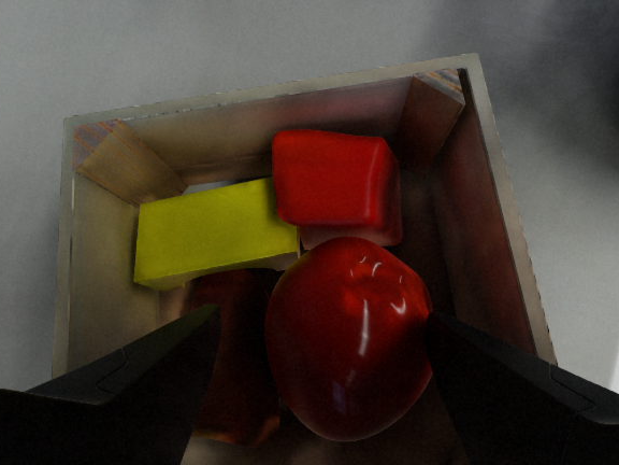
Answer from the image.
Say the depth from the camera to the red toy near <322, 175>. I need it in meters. 0.130 m
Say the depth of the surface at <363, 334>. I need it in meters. 0.106 m
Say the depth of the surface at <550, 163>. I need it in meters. 0.172 m
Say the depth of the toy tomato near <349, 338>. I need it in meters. 0.106 m
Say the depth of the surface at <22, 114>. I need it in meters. 0.197 m
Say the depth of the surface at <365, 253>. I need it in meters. 0.118 m
